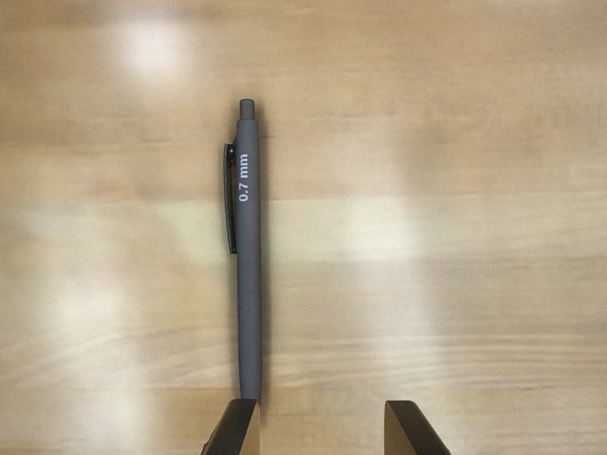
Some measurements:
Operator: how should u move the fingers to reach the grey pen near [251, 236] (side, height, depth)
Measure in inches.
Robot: Move 1.0 inches to the left, 1.8 inches up and 4.0 inches forward.
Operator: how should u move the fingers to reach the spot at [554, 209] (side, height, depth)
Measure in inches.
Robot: Move 3.9 inches to the right, 2.2 inches up and 4.0 inches forward.
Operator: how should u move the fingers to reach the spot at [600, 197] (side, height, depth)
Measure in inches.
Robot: Move 4.6 inches to the right, 2.4 inches up and 4.0 inches forward.
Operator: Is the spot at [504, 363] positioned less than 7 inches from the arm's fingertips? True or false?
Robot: true
